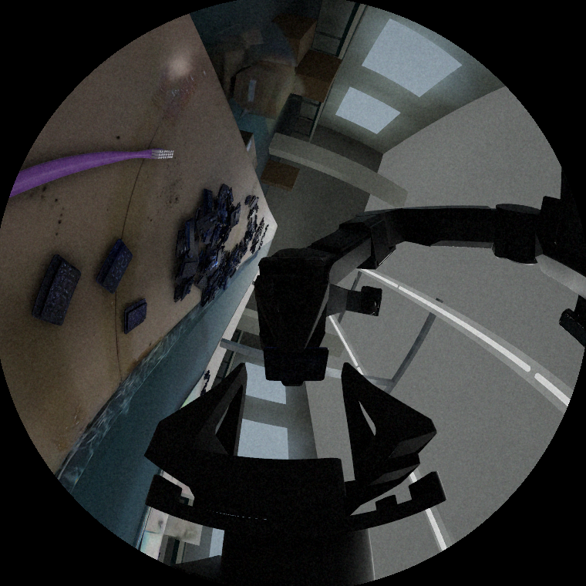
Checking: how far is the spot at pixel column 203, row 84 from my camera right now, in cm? 12.4
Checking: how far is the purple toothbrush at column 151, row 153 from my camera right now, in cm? 11.8
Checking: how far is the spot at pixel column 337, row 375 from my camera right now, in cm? 125.3
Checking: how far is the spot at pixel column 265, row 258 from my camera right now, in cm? 19.9
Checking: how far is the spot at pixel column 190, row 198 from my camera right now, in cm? 24.9
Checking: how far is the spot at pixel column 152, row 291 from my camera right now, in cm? 23.0
